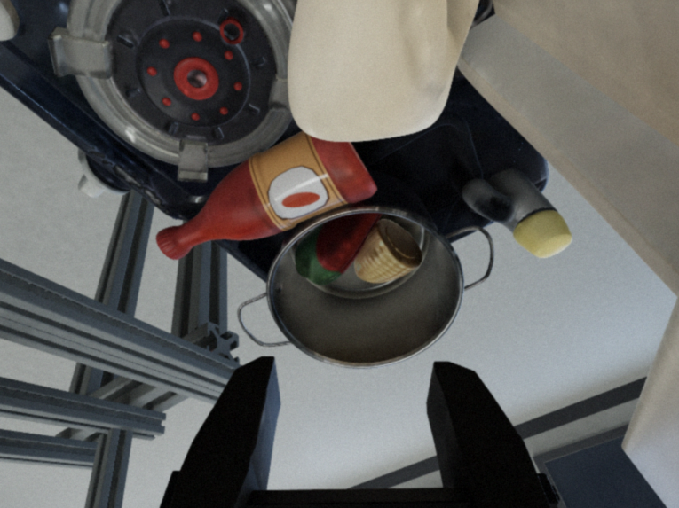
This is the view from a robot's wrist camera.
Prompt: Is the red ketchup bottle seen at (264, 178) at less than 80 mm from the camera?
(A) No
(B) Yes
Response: (A) No

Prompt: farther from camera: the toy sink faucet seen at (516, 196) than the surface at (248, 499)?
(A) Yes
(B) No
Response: (A) Yes

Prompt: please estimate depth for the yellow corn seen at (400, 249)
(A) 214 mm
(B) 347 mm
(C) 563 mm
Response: (A) 214 mm

